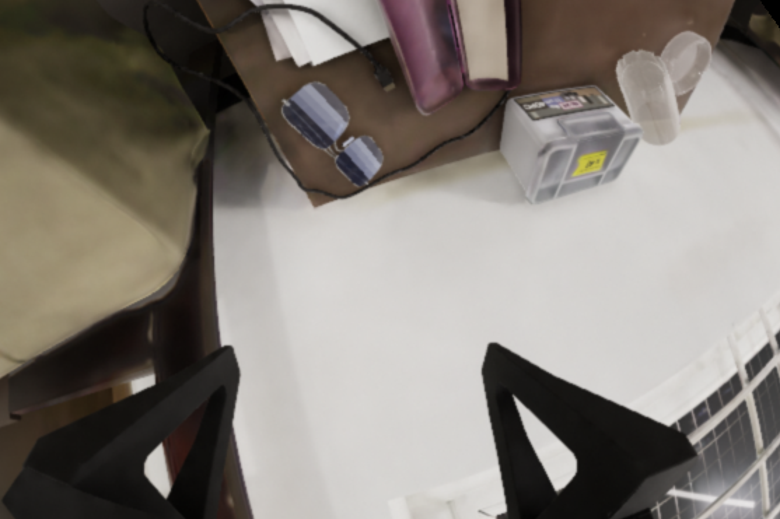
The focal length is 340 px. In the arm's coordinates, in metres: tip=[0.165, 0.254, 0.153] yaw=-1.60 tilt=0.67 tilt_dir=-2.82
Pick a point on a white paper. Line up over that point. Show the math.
White paper: pixel (293, 46)
Where the gripper would land: (279, 59)
Error right in the image ≈ 0.012 m
Error up in the image ≈ 0.010 m
Image right, in the arm's axes = (cos(yaw), sin(yaw)) = (cos(-1.60), sin(-1.60)) = (-0.029, -1.000)
Image up, in the arm's axes = (-sin(yaw), cos(yaw)) = (1.000, -0.029)
Move = error right × image right + error up × image up = 0.012 × (-0.029, -1.000) + 0.010 × (1.000, -0.029) = (0.010, -0.012) m
Goal = tip + move = (0.165, 0.254) + (0.010, -0.012) = (0.175, 0.242) m
Length of the move = √(0.010² + (-0.012)²) = 0.016 m
Already lined up (within 0.02 m)? 0.016 < 0.02, so yes
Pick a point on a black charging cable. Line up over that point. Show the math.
Black charging cable: pixel (381, 77)
Where the gripper would land: (279, 59)
Error right in the image ≈ 0.075 m
Error up in the image ≈ -0.026 m
Image right, in the arm's axes = (cos(yaw), sin(yaw)) = (cos(-1.60), sin(-1.60)) = (-0.029, -1.000)
Image up, in the arm's axes = (-sin(yaw), cos(yaw)) = (1.000, -0.029)
Move = error right × image right + error up × image up = 0.075 × (-0.029, -1.000) + (-0.026) × (1.000, -0.029) = (-0.028, -0.074) m
Goal = tip + move = (0.165, 0.254) + (-0.028, -0.074) = (0.137, 0.180) m
Length of the move = √((-0.028)² + (-0.074)²) = 0.079 m
Already lined up (within 0.02 m)? 0.079 ≥ 0.02, so no
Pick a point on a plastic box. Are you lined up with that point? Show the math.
Plastic box: pixel (567, 141)
Where the gripper would land: (279, 59)
Error right in the image ≈ 0.230 m
Error up in the image ≈ -0.056 m
Image right, in the arm's axes = (cos(yaw), sin(yaw)) = (cos(-1.60), sin(-1.60)) = (-0.029, -1.000)
Image up, in the arm's axes = (-sin(yaw), cos(yaw)) = (1.000, -0.029)
Move = error right × image right + error up × image up = 0.230 × (-0.029, -1.000) + (-0.056) × (1.000, -0.029) = (-0.063, -0.228) m
Goal = tip + move = (0.165, 0.254) + (-0.063, -0.228) = (0.102, 0.026) m
Length of the move = √((-0.063)² + (-0.228)²) = 0.237 m
Lined up (within 0.02 m)? 0.237 ≥ 0.02, so no
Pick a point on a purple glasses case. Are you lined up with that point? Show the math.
Purple glasses case: pixel (412, 7)
Where the gripper would land: (279, 59)
Error right in the image ≈ 0.095 m
Error up in the image ≈ 0.035 m
Image right, in the arm's axes = (cos(yaw), sin(yaw)) = (cos(-1.60), sin(-1.60)) = (-0.029, -1.000)
Image up, in the arm's axes = (-sin(yaw), cos(yaw)) = (1.000, -0.029)
Move = error right × image right + error up × image up = 0.095 × (-0.029, -1.000) + 0.035 × (1.000, -0.029) = (0.032, -0.096) m
Goal = tip + move = (0.165, 0.254) + (0.032, -0.096) = (0.197, 0.158) m
Length of the move = √(0.032² + (-0.096)²) = 0.101 m
Lined up (within 0.02 m)? 0.101 ≥ 0.02, so no
